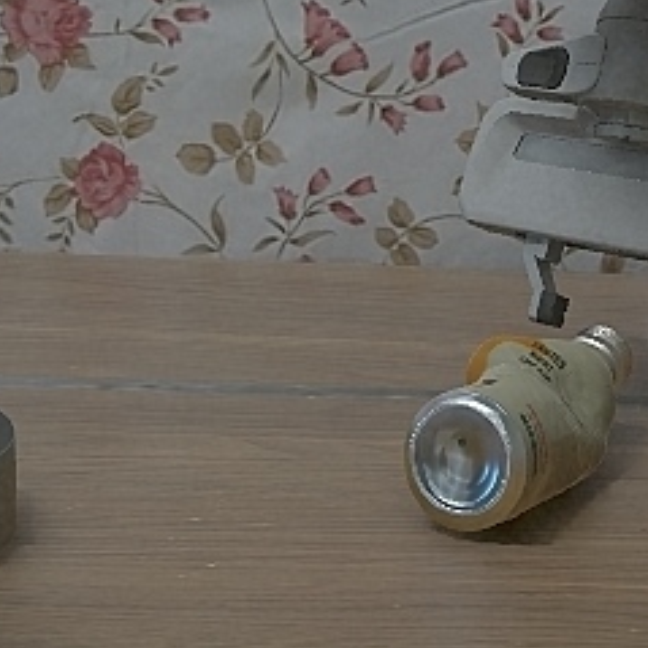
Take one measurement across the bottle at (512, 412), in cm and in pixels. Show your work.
Physical size ≈ 8.6 cm
Endpoints: (466, 366), (580, 479)
Size in pixels = sqrt((580 - 466)^2 + (479 - 366)^2) = 161 px
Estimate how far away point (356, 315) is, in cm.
138.6
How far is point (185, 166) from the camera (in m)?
1.490
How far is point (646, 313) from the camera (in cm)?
141.7
